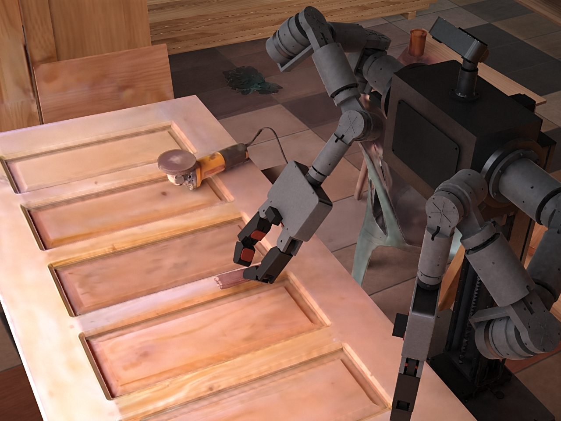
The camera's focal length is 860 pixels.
How far are the yellow disc sander at pixel (174, 164) and the orange-brown tin at pixel (414, 51) from each other in m? No need to be exact.
Answer:
Approximately 1.6 m.
Which sits further from the lens, the orange-brown tin at pixel (414, 51) or the point at (58, 334)?
Answer:
The orange-brown tin at pixel (414, 51).
How far off is the point at (409, 153) from whoever took this picture in m? No need to be exact.
Answer:
Approximately 2.0 m.
